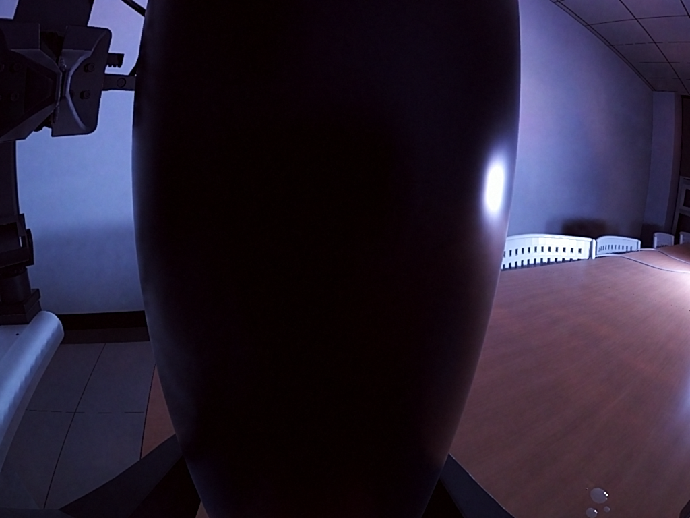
- which one closer to camera, the surface at (487, 463) or the surface at (201, 82)?
- I'd say the surface at (201, 82).
- Estimate the depth separation of the surface at (85, 135) relative to the surface at (521, 255). (in cm)
- Just about 51.1 cm.
- Looking from the camera, how much further away is the surface at (40, 125) than the surface at (20, 132) in cm?
- That's about 3.1 cm.
- Can you tell how far the surface at (54, 365) is from the camera in cm?
- Somewhere near 120.8 cm.
